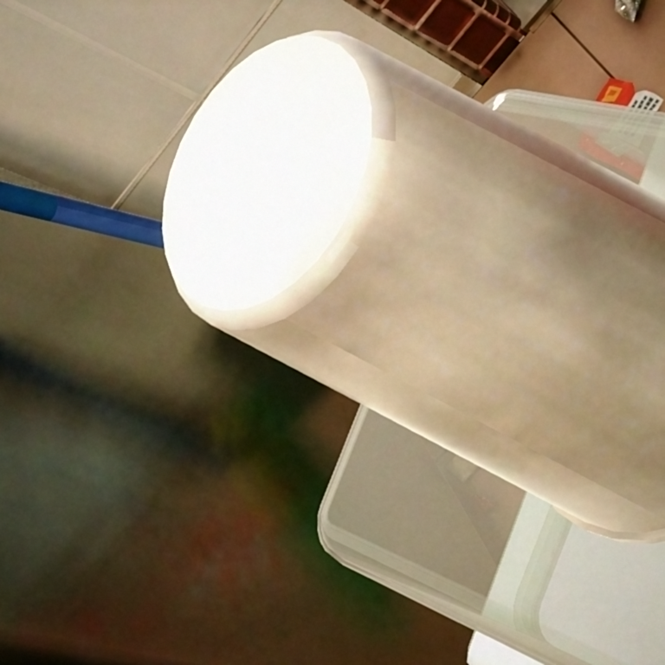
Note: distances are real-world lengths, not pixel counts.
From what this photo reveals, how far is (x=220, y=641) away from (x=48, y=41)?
0.63m

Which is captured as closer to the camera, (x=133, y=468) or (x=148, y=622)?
(x=148, y=622)

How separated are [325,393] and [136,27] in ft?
1.25

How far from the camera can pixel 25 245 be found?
1.35 m

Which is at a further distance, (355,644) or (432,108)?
(355,644)

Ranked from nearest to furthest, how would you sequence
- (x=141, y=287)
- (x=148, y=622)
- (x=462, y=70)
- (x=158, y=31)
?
(x=148, y=622), (x=141, y=287), (x=158, y=31), (x=462, y=70)

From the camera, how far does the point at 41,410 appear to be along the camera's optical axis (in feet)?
3.85

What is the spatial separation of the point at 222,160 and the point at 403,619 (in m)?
1.00

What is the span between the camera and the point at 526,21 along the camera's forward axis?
1736mm

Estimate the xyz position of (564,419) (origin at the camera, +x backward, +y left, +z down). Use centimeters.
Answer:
(-37.3, -5.2, 1.9)

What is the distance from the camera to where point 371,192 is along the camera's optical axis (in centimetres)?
31.8

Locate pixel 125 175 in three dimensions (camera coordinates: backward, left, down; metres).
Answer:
(-1.647, 0.205, -0.155)

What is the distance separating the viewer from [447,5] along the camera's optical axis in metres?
1.67

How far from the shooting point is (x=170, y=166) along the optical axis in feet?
5.46

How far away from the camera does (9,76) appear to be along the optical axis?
1.51 m

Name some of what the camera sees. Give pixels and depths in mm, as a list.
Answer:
- white tapered container [441, 306]: 336 mm

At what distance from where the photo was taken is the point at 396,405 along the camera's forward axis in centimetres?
36.3
